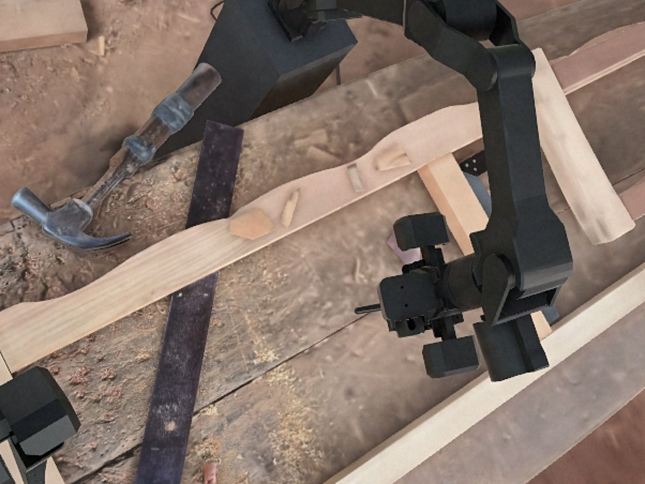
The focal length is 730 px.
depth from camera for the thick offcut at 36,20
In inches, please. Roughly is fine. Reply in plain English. 62in or so.
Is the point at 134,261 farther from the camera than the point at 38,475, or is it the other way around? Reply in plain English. The point at 134,261, by depth.
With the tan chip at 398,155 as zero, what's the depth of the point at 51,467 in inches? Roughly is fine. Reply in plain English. Estimated -9in.
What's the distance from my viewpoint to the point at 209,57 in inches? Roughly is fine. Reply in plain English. That's 45in.
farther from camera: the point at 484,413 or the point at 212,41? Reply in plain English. The point at 212,41, I'd say.
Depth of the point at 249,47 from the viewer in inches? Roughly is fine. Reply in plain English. 41in from the camera.
